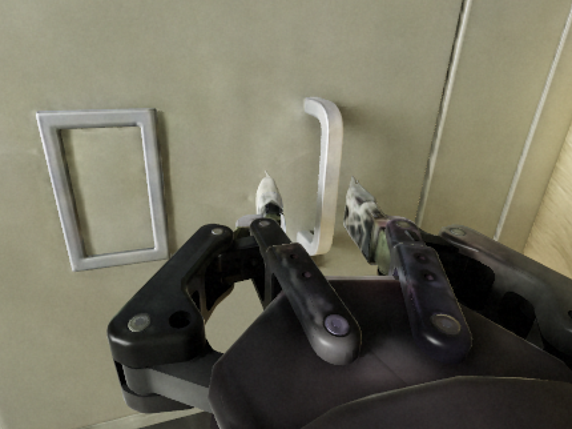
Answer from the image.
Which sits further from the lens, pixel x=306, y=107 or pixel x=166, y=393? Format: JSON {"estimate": "pixel x=306, y=107"}
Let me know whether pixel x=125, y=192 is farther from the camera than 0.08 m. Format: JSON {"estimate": true}
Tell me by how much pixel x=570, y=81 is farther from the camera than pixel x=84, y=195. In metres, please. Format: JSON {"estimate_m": 0.093}
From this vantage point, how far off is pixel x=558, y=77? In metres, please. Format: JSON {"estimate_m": 0.248}
